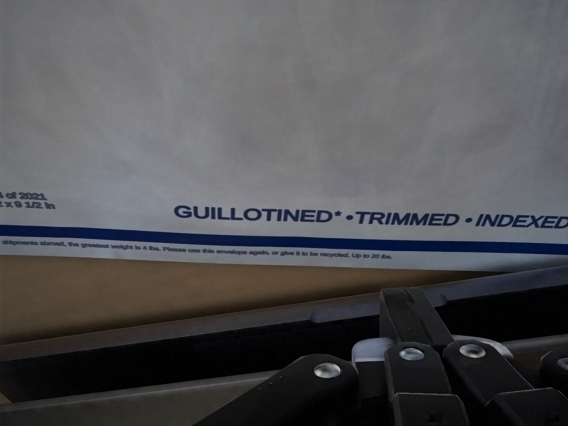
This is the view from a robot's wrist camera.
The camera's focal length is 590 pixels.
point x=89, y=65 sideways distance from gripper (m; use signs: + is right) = -0.089
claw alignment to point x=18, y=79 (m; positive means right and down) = [-0.111, -0.067]
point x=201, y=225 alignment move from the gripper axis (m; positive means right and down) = [-0.063, -0.014]
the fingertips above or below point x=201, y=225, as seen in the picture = below
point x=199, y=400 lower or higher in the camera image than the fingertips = lower
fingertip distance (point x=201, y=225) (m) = 0.081
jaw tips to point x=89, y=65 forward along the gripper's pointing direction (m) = 0.019
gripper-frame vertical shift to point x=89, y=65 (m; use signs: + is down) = -0.071
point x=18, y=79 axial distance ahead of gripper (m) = 0.021
